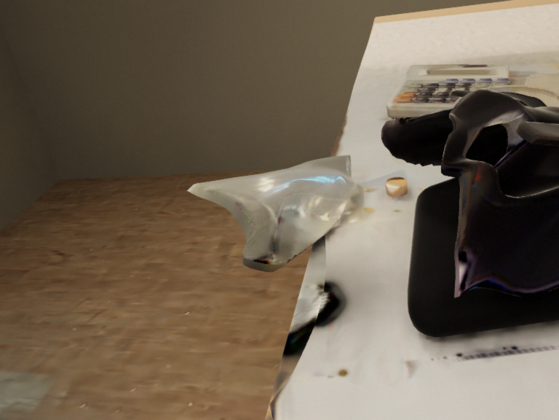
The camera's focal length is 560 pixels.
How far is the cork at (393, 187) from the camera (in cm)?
40.7
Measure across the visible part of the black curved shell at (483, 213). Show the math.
Actual span: about 12.1 cm
Edge pixels: (465, 90), (500, 328)
Span in pixels = sqrt((500 - 465)^2 + (328 - 90)^2) = 241 px
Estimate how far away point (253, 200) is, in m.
0.390
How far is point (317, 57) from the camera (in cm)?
227.0
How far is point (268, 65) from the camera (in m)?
2.332
